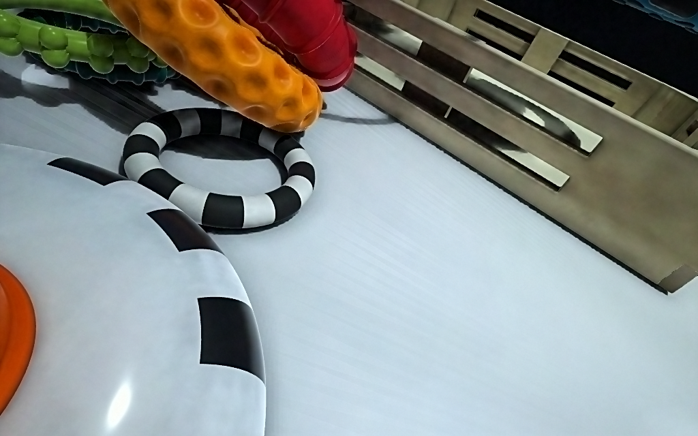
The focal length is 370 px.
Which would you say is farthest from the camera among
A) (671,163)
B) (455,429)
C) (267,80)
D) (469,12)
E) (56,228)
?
(469,12)

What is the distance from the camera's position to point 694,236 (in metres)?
0.149

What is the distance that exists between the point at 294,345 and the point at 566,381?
0.081 m

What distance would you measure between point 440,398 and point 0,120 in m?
0.151

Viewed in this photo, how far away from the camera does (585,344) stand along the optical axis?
122 mm

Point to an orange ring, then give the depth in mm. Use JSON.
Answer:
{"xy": [279, 99], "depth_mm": 118}

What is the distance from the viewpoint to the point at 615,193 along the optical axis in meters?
0.160

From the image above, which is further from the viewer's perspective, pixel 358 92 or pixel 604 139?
pixel 358 92

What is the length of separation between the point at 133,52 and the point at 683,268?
231 mm

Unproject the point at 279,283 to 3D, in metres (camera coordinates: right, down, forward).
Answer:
(-0.019, 0.018, 0.101)

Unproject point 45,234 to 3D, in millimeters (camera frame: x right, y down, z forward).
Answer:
(-50, 3, 60)

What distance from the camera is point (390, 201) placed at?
0.486ft

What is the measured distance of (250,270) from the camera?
0.101 metres

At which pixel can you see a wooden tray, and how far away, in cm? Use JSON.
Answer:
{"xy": [623, 160], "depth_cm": 15.4}

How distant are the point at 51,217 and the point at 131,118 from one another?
85mm

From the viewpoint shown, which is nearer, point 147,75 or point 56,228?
point 56,228

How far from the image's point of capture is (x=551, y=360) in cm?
11.2

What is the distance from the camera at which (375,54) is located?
0.204 m

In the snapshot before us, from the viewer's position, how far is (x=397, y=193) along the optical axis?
0.154 metres
